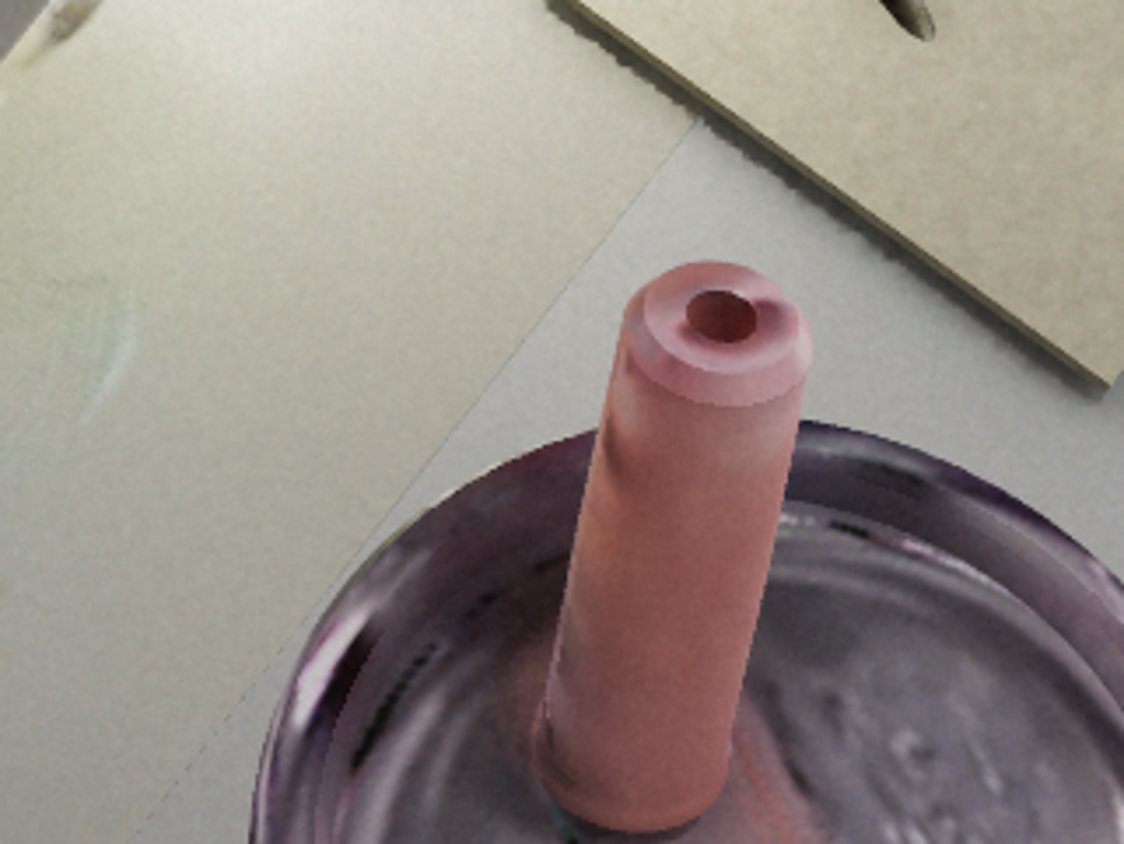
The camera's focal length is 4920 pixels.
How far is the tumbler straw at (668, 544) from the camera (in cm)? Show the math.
Physical size: about 1.6 cm
Opposite edges: (578, 526), (769, 565)
Size in the image = sqrt((769 - 578)^2 + (565 - 526)^2) = 195 px
Depth = focal length * physical size / size in the image = 4920 * 1.6 / 195 = 40.4 cm
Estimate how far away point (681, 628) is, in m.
0.418
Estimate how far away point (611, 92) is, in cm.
68.2
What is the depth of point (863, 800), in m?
0.448
